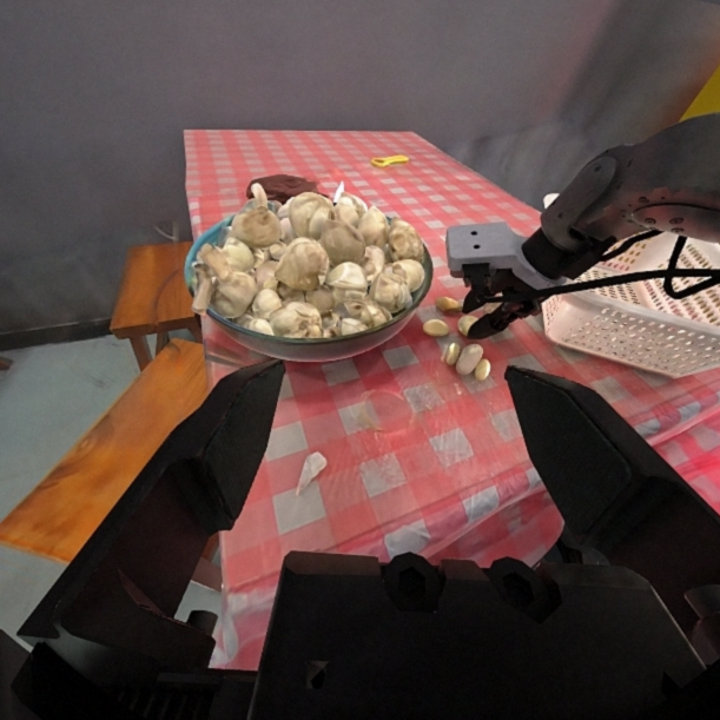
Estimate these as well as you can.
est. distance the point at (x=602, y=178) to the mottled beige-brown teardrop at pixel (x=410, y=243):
0.16 metres
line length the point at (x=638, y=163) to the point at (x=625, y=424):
0.21 metres
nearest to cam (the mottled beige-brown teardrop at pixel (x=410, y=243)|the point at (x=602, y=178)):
The point at (x=602, y=178)
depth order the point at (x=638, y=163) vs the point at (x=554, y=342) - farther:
The point at (x=554, y=342)
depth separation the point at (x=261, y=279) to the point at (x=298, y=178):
0.33 metres
